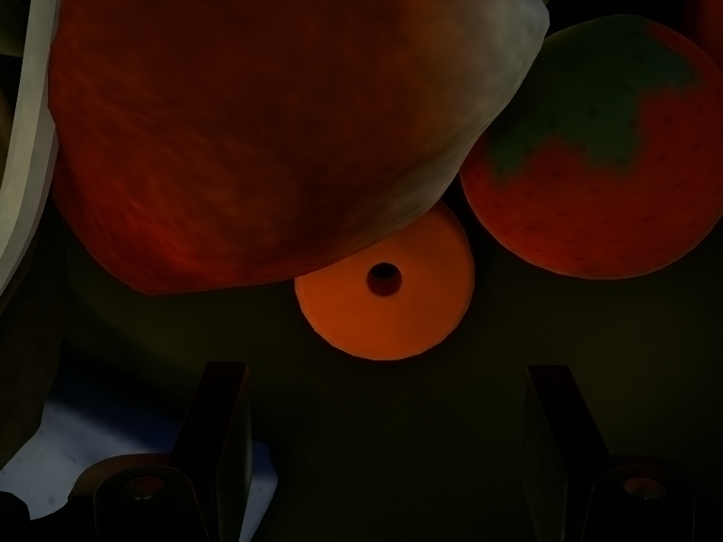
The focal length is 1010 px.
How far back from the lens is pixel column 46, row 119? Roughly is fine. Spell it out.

Fifteen centimetres

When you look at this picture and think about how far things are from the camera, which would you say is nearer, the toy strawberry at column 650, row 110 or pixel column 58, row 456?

The toy strawberry at column 650, row 110

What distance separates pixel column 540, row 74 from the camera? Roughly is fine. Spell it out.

Seventeen centimetres

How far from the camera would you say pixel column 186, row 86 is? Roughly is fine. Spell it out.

Twelve centimetres

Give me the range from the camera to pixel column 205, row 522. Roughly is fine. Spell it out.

Thirteen centimetres

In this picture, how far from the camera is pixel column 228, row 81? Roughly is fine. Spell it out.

Twelve centimetres

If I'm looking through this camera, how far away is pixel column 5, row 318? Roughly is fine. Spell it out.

Nineteen centimetres

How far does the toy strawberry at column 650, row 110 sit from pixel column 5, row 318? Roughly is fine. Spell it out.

Twelve centimetres

